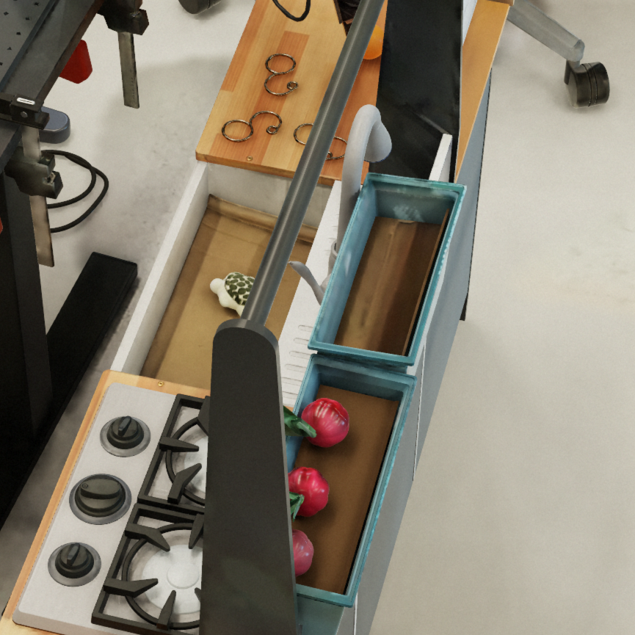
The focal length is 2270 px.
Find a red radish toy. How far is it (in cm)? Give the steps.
Location: (316, 418)
Opposite edges: (315, 400), (318, 445)
Size in pixels = √((318 - 315)² + (445 - 400)²) = 45 px
Physical size ≈ 4.1 cm
Depth = focal length × physical size / size in pixels = 2270 × 4.1 / 45 = 206.8 cm
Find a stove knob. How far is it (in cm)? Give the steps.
Location: (106, 501)
Opposite edges: (75, 495), (125, 495)
Size in pixels = 125 - 75 = 50 px
Physical size ≈ 4.9 cm
Depth = focal length × physical size / size in pixels = 2270 × 4.9 / 50 = 222.5 cm
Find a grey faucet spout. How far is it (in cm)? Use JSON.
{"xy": [373, 141], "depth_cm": 233.6}
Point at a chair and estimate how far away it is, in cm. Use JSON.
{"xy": [584, 90], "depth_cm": 339.1}
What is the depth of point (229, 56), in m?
3.504
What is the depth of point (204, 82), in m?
3.466
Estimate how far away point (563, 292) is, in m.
3.195
